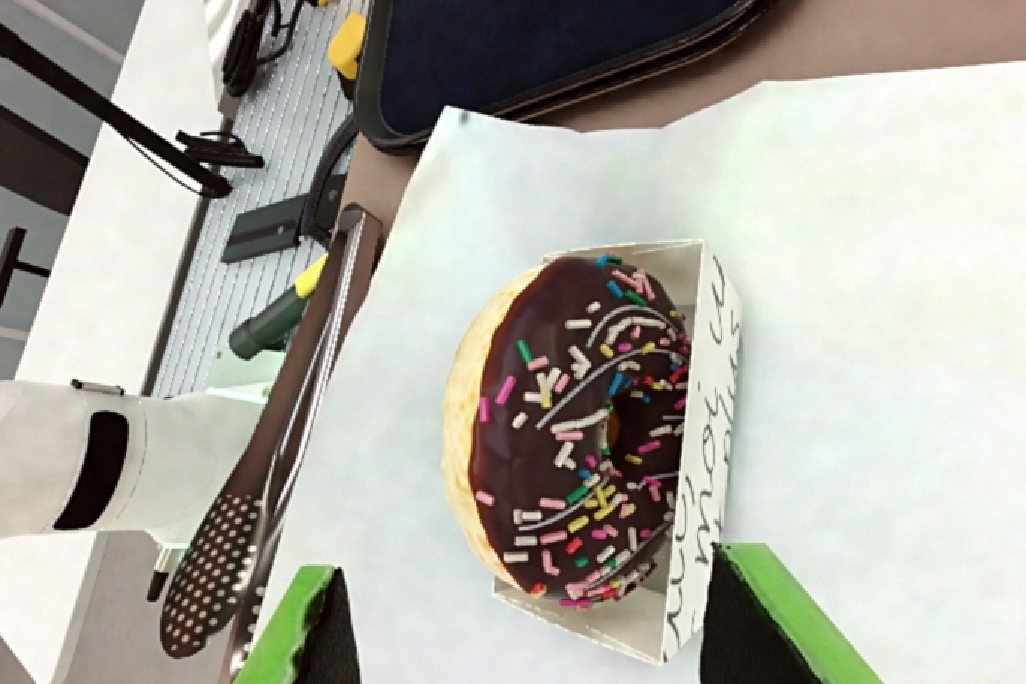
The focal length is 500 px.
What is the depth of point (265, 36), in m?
0.822
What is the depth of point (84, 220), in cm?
109.2
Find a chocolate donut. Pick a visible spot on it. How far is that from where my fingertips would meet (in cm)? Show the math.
Where the fingertips would meet: pixel (538, 590), depth ~ 8.0 cm
Chocolate donut: pixel (558, 520), depth ~ 11.2 cm
Ahead = object depth - fingertip depth = 11.2 - 8.0 = 3.2 cm
Right of the fingertips ~ 0.7 cm
Down from the fingertips ~ -0.1 cm
Total distance = sqrt(ahead**2 + right**2 + down**2) = sqrt(3.2**2 + 0.7**2 + (-0.1)**2) = 3.3 cm
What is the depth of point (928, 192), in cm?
14.6
